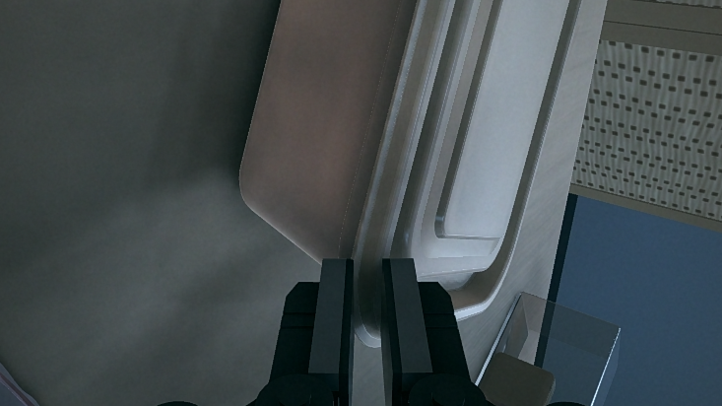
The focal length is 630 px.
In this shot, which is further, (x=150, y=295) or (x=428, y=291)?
(x=150, y=295)

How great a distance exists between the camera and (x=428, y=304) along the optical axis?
0.411ft

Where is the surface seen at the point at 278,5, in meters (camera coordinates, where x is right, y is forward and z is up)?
(-0.024, 0.182, 0.057)

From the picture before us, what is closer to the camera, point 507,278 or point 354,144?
point 354,144

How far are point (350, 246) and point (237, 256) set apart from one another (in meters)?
0.067

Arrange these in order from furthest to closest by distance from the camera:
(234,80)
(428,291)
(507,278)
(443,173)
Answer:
(507,278), (234,80), (443,173), (428,291)

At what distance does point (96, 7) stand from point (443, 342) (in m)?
0.101

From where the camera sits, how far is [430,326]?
4.70 inches

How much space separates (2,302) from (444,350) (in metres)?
0.096

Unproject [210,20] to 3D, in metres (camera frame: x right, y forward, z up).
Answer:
(-0.039, 0.162, 0.047)

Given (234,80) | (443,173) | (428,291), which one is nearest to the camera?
(428,291)

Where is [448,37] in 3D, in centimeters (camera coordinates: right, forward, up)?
(2.0, 14.4, 3.8)

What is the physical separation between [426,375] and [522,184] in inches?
5.71

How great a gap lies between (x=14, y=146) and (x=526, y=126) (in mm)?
145

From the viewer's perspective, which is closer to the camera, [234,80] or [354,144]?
[354,144]

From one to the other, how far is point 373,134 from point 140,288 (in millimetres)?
78

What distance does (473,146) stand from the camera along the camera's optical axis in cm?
16.1

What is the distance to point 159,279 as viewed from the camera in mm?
172

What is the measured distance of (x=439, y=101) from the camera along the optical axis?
0.145 metres

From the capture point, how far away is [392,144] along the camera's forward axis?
0.132 metres

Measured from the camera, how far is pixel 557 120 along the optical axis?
45.7 cm

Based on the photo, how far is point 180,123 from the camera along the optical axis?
0.163 metres

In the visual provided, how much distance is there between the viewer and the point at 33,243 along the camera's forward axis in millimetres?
138
